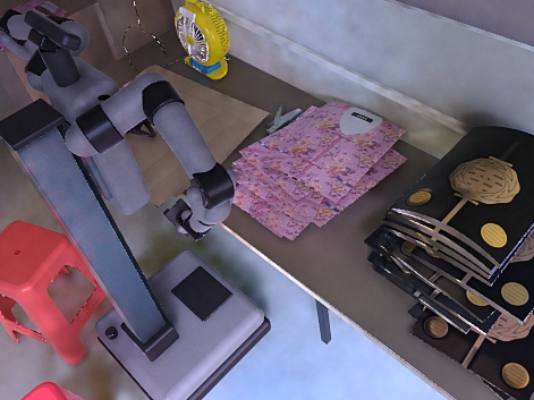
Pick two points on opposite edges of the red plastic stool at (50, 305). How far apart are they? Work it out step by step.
Physical size ≈ 58.1 cm
Edges: (1, 231), (84, 355)
Apparent size = sqrt((84 - 1)^2 + (355 - 231)^2) = 149 px
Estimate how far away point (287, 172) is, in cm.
157.9
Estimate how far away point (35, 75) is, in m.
1.320
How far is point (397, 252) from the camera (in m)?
1.326
